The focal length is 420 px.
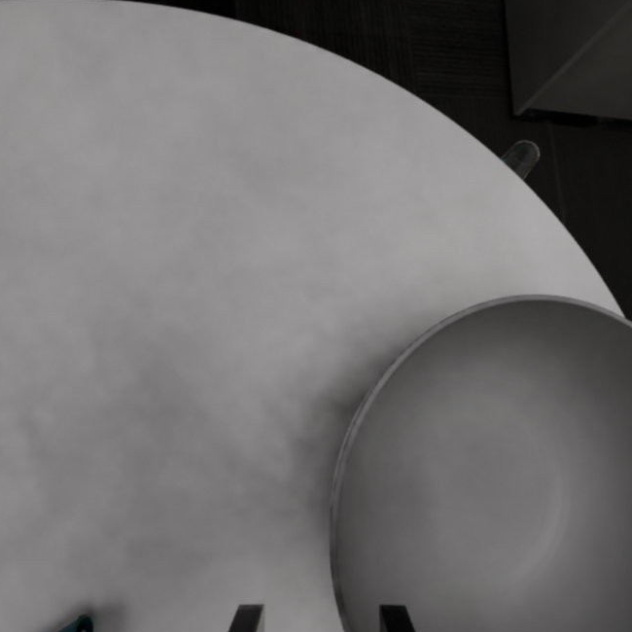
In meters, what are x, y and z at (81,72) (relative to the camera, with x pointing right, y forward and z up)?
(-0.116, 0.213, 0.120)

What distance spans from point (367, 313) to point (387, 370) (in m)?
0.077

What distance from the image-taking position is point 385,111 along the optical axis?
0.241m

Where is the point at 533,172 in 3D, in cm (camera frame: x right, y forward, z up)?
(58.4, 112.9, 38.4)

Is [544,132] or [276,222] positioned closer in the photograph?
[276,222]

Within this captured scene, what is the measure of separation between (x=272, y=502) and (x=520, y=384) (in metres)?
0.140

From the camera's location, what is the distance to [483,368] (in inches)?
8.40

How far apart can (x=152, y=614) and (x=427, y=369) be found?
0.167 meters

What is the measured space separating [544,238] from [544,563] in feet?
0.580

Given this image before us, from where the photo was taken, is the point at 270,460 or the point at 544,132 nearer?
the point at 270,460

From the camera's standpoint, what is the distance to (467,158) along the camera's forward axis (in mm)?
245

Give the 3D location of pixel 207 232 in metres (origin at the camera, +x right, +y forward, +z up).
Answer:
(-0.054, 0.211, 0.041)

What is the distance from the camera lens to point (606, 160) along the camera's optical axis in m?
1.178

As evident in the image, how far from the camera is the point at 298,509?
197 mm

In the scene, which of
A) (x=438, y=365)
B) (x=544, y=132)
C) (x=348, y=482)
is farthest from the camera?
(x=544, y=132)

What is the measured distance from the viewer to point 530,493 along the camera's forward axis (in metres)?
0.214

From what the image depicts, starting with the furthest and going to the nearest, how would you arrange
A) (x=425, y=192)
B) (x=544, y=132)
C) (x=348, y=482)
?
(x=544, y=132), (x=425, y=192), (x=348, y=482)

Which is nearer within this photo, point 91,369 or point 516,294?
point 91,369

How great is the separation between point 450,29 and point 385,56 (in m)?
0.216

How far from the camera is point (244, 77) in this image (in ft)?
0.749

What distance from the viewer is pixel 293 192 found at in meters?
0.223

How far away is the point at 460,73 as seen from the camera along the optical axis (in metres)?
1.134

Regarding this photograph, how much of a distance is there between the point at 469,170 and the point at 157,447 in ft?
0.735
